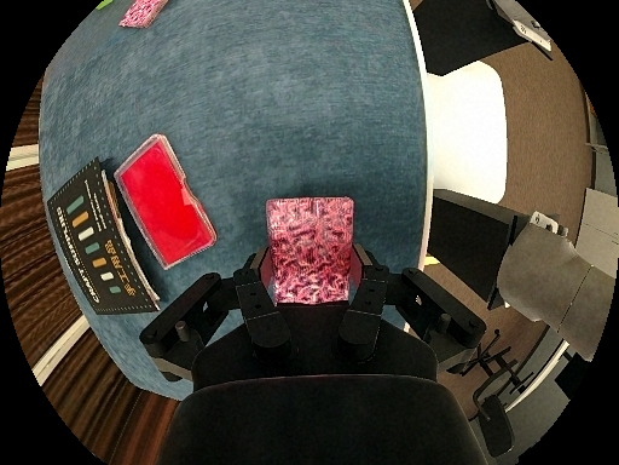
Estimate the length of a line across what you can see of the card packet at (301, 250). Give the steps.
True span ~ 5.7 cm
Endpoints: (269, 252), (350, 249)
Span in pixels = sqrt((350 - 269)**2 + (252 - 249)**2) = 81 px
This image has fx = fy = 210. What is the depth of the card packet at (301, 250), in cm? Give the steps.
Depth = focal length * true span / span in pixels = 210 * 5.7 / 81 = 14.8 cm
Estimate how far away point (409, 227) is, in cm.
21.0
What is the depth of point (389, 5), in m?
0.13
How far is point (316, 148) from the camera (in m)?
0.18
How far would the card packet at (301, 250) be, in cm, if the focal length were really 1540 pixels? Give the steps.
Depth = focal length * true span / span in pixels = 1540 * 5.7 / 81 = 108.4 cm
